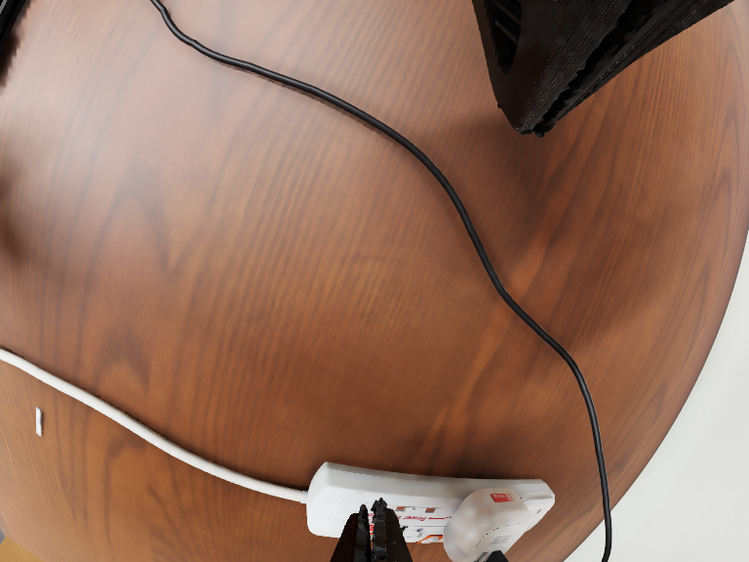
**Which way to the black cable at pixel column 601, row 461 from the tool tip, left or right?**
right

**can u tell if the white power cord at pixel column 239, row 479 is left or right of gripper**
left

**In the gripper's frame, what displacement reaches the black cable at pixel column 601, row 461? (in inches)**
right 4.7, down 1.0, forward 1.3

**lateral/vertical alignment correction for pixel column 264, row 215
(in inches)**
left 2.1, up 3.5

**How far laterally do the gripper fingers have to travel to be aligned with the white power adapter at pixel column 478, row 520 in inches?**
right 2.6

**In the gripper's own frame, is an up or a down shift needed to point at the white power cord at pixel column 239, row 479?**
down

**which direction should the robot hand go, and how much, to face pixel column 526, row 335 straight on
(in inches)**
right 3.9, up 0.5

